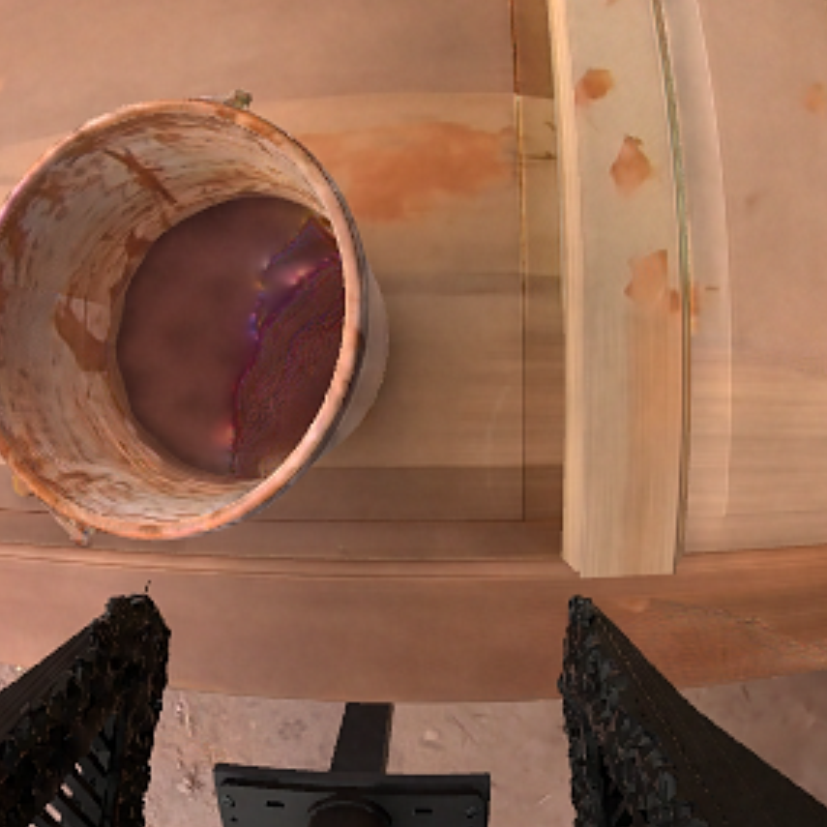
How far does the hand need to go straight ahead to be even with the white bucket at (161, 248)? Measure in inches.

~11.6 inches

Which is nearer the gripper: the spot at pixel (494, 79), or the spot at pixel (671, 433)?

The spot at pixel (671, 433)

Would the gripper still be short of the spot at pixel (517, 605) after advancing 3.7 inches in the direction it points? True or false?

True

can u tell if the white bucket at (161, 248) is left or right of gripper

Left

